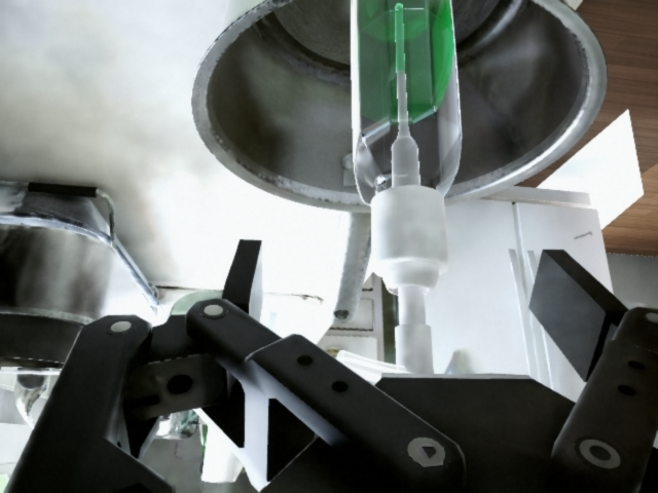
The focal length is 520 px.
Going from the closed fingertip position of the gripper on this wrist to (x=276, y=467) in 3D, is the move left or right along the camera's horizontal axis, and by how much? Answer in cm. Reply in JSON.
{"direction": "left", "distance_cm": 3.2}

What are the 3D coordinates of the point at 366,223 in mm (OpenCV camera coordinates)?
(21, -13, 298)

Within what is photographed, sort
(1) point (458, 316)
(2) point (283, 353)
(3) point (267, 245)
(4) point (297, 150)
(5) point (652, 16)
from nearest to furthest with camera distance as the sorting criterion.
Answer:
(2) point (283, 353) < (4) point (297, 150) < (3) point (267, 245) < (5) point (652, 16) < (1) point (458, 316)

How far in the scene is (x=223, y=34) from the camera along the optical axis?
16.0 centimetres

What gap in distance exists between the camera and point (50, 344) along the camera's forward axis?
1.230ft

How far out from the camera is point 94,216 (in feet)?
1.49

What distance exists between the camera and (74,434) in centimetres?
8.0

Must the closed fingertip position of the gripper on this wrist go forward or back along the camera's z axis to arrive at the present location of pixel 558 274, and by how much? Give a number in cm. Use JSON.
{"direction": "back", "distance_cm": 2.5}

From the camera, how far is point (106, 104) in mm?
330

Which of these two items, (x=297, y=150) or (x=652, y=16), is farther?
(x=652, y=16)

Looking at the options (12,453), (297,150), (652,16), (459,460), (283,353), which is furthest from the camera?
(652,16)

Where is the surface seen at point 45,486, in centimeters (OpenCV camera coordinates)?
(-3.9, 3.3, 7.1)

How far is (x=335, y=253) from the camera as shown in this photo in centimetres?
33.1

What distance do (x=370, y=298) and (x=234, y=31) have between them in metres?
2.00

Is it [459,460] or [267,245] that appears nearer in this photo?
[459,460]

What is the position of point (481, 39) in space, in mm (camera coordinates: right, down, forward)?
(77, -105, 265)

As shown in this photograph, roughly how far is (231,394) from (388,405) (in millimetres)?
51

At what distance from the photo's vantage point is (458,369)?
6.302 ft

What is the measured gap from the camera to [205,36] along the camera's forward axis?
27.5cm

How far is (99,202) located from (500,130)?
0.36m

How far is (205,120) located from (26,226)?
242mm

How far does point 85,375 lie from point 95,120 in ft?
0.98

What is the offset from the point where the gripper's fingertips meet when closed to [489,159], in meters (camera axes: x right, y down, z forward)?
(0.057, -0.046, 0.081)

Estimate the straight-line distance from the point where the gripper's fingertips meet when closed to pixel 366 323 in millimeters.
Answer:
1948

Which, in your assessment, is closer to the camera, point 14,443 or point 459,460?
point 459,460

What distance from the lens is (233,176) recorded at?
417mm

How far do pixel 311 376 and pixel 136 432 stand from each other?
47mm
